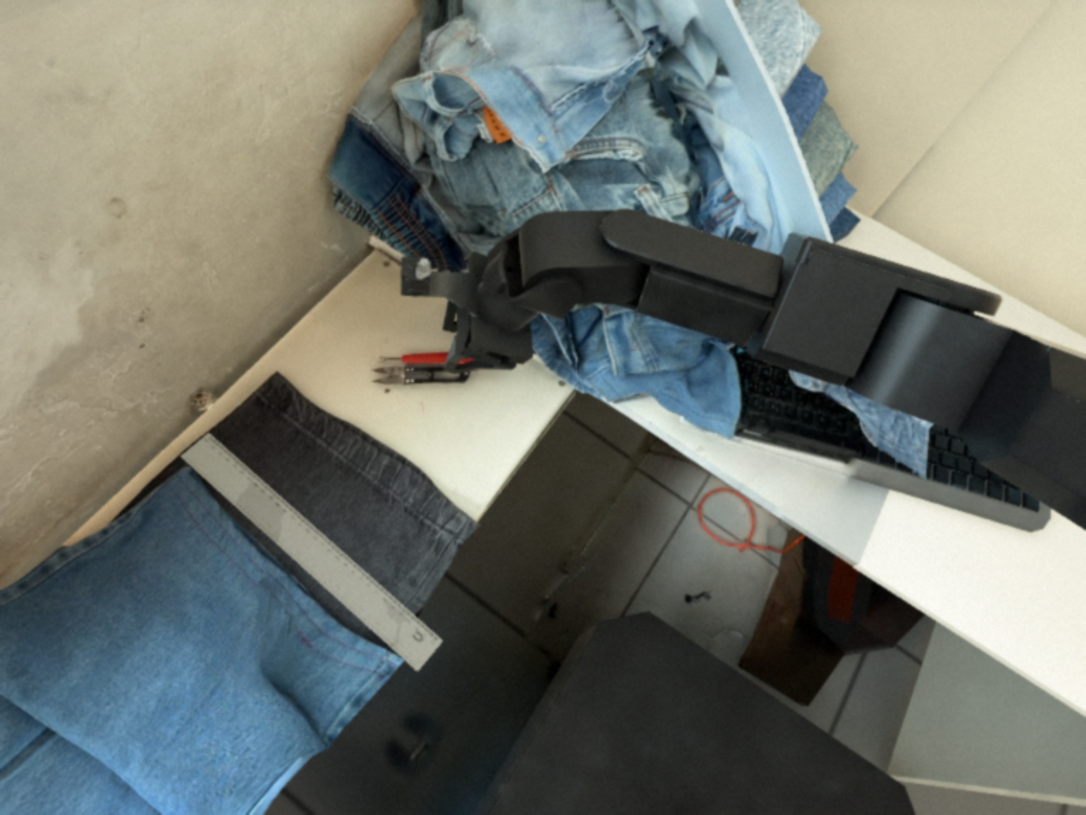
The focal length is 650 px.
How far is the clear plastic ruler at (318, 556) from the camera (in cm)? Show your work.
True span ≈ 31.0 cm
Edges: (193, 445), (430, 656)
Span in the image = √((430 - 193)² + (656 - 445)²) = 317 px
Depth = focal length × true span / span in the image = 650 × 31.0 / 317 = 63.6 cm
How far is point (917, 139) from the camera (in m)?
0.799
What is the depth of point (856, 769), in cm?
104.4
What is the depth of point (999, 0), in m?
0.658
